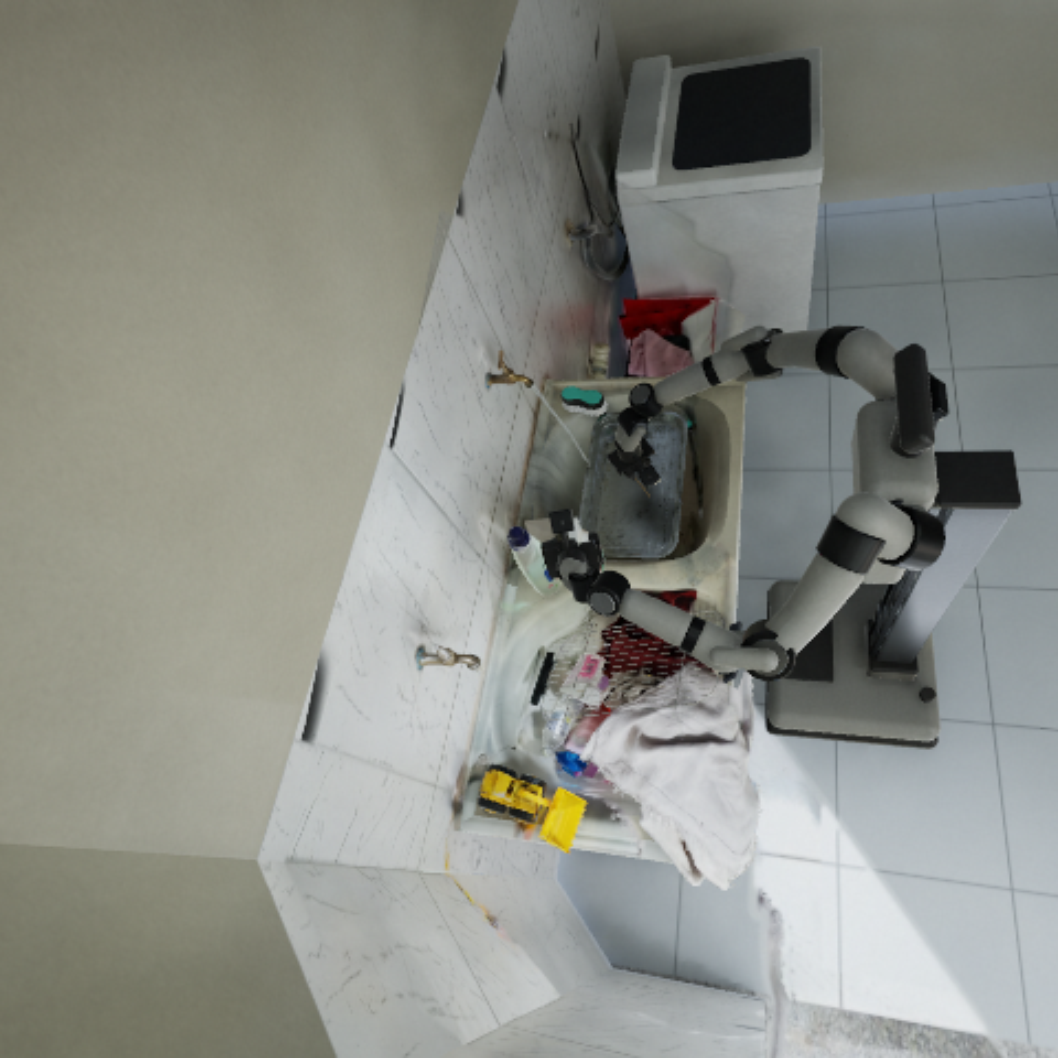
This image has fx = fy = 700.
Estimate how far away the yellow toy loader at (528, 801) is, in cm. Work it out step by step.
True size ≈ 21.3 cm
Edge pixels: (482, 779), (577, 826)
Size in the image = √((577 - 482)² + (826 - 779)²) = 106 px
Distance = focal length · true size / size in the image = 700 · 21.3 / 106 = 140.7 cm
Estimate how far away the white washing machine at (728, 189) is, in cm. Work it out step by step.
True size ≈ 61.6 cm
Edge pixels: (617, 189), (819, 189)
Size in the image = 819 - 617 = 202 px
Distance = focal length · true size / size in the image = 700 · 61.6 / 202 = 213.5 cm
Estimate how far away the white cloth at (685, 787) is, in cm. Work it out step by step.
True size ≈ 30.2 cm
Edge pixels: (642, 826), (753, 727)
Size in the image = √((753 - 642)² + (826 - 727)²) = 149 px
Distance = focal length · true size / size in the image = 700 · 30.2 / 149 = 141.9 cm
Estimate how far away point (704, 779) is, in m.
1.36
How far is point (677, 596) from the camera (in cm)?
158.8
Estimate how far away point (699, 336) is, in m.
2.45
